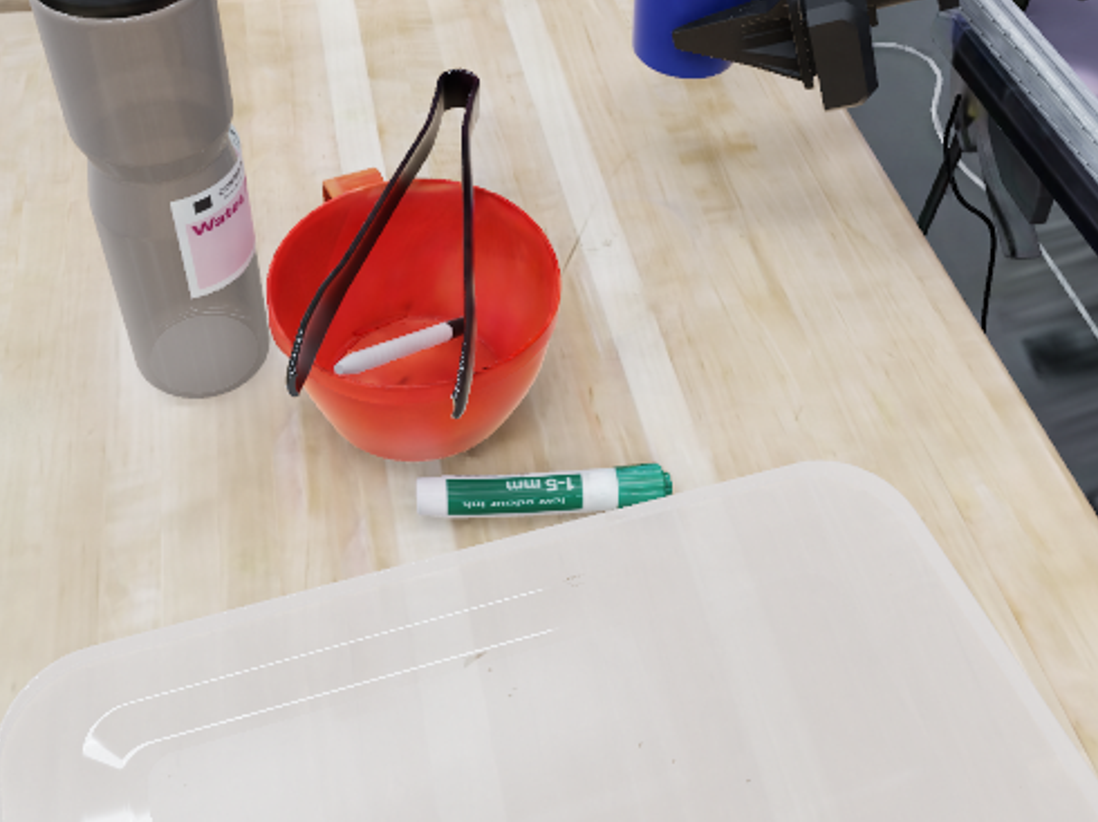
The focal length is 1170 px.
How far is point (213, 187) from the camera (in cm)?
50.1
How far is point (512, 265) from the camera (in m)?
0.60
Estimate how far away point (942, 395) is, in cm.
61.1
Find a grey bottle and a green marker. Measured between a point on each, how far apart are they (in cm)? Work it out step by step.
Grey bottle: pixel (155, 166), depth ~ 47.9 cm
Green marker: pixel (529, 493), depth ~ 54.5 cm
Offset across the image ~ 21.2 cm
Depth offset = 54.5 - 47.9 = 6.6 cm
Total distance = sqrt(offset across the image**2 + depth offset**2) = sqrt(21.2**2 + 6.6**2) = 22.2 cm
